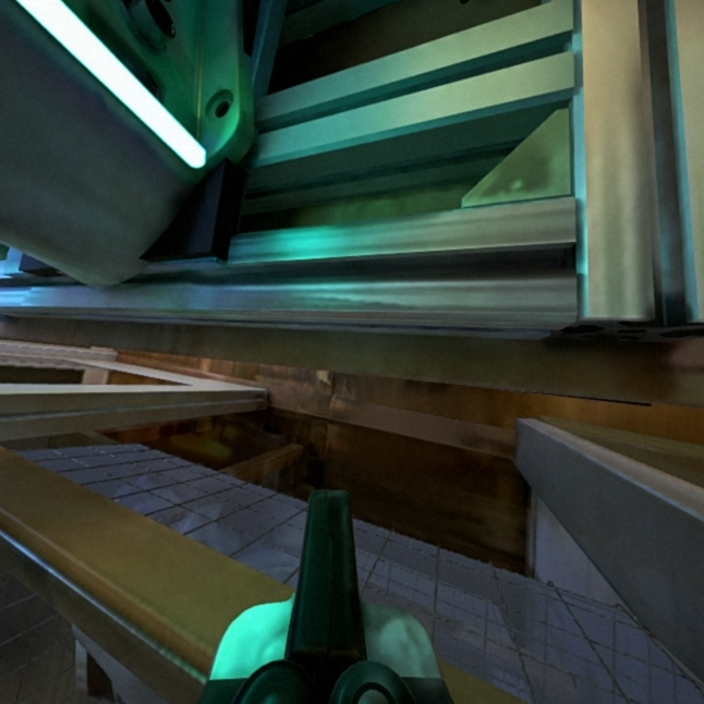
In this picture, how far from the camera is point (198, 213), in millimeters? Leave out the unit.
123
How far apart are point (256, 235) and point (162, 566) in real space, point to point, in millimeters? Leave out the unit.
140
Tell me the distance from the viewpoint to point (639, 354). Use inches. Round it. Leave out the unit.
4
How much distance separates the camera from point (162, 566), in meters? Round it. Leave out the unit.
0.11
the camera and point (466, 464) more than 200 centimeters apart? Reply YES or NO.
NO.
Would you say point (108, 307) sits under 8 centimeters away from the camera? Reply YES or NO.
NO.
